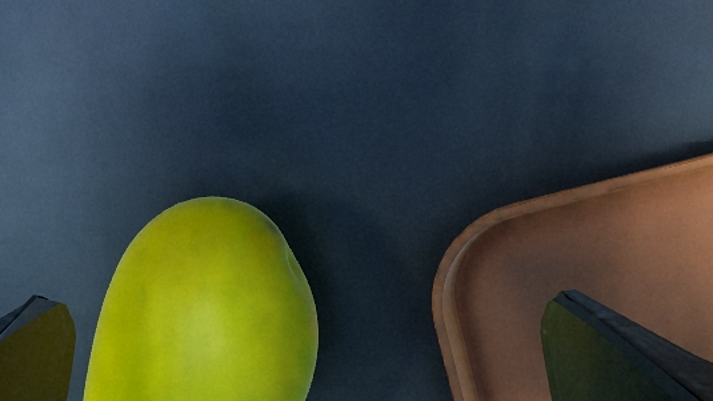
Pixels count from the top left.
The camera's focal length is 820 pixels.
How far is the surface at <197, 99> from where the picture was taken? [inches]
9.7
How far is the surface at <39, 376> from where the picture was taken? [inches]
5.1
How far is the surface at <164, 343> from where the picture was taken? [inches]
8.0
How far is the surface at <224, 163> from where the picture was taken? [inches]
9.8
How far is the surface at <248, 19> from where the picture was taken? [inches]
9.4
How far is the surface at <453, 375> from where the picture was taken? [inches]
9.4
